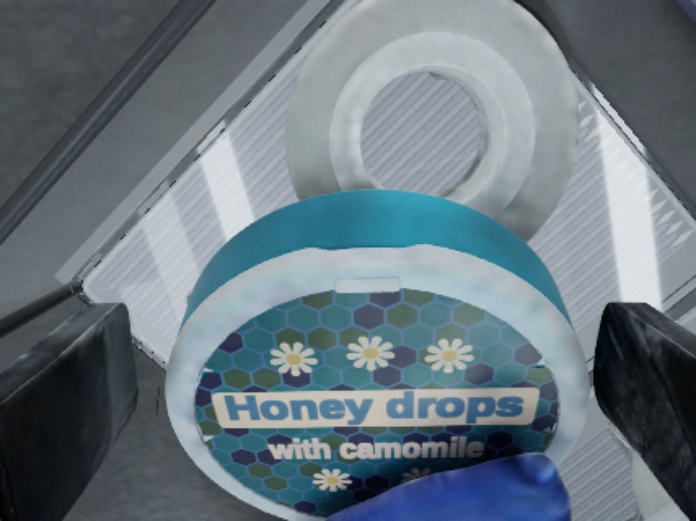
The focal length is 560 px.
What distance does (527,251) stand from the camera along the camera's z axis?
0.098 meters

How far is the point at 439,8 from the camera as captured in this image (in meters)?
0.096

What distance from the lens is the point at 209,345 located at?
92 mm

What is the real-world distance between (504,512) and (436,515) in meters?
0.012

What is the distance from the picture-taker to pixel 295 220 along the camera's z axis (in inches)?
3.64

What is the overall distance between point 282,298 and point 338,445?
3.7cm

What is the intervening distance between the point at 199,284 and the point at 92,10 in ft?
0.211

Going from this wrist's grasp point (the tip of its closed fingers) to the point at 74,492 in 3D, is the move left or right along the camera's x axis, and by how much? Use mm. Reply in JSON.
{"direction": "left", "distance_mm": 42}

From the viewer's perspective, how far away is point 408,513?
10.4cm

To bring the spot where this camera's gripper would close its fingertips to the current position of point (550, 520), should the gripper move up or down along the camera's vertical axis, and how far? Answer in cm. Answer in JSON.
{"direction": "down", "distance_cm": 3.2}

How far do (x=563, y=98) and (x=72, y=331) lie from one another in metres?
0.091

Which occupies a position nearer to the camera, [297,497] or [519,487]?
[519,487]

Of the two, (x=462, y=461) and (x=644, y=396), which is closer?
(x=644, y=396)

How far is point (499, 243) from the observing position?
0.303ft

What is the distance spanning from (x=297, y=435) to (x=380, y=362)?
0.082ft

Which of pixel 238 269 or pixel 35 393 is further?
pixel 238 269

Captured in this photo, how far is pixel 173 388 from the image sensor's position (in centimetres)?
9.8

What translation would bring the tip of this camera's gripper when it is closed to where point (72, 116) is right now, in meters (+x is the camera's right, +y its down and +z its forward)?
(-0.063, -0.046, 0.006)

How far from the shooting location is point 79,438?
0.266 ft

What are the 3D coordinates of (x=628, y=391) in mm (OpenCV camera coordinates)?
(47, 22, 93)

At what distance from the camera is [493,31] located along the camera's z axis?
0.097m

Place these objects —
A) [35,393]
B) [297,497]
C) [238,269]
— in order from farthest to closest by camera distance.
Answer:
[297,497] → [238,269] → [35,393]

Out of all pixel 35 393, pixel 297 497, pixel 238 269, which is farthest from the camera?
pixel 297 497

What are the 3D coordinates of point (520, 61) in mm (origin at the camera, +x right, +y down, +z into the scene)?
(30, -35, 98)

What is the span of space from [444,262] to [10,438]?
6.0 cm

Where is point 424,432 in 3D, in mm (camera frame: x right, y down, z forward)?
(14, 32, 104)

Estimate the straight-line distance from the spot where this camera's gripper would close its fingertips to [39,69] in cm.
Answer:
8.9
